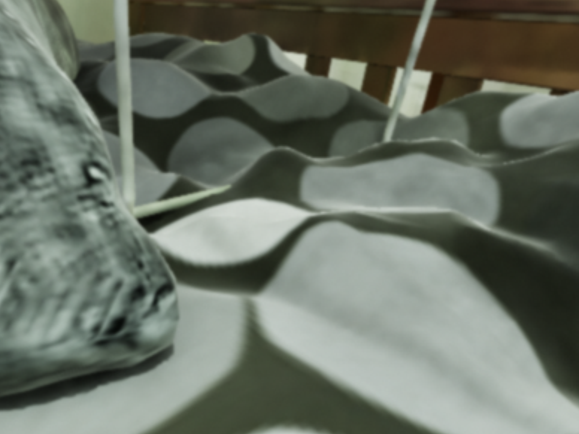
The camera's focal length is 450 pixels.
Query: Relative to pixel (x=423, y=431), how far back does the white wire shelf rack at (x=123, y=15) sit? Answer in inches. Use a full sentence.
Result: From the camera, the white wire shelf rack at (x=123, y=15) is more distant than pixel (x=423, y=431) by 3.4 inches.
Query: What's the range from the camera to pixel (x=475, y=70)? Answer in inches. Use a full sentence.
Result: The range from the camera to pixel (x=475, y=70) is 18.7 inches.
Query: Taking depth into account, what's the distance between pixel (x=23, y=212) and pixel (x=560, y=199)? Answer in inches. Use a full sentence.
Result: Pixel (x=23, y=212) and pixel (x=560, y=199) sit about 8.7 inches from each other.
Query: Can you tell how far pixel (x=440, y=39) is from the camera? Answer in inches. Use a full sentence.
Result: Pixel (x=440, y=39) sits 19.5 inches from the camera.
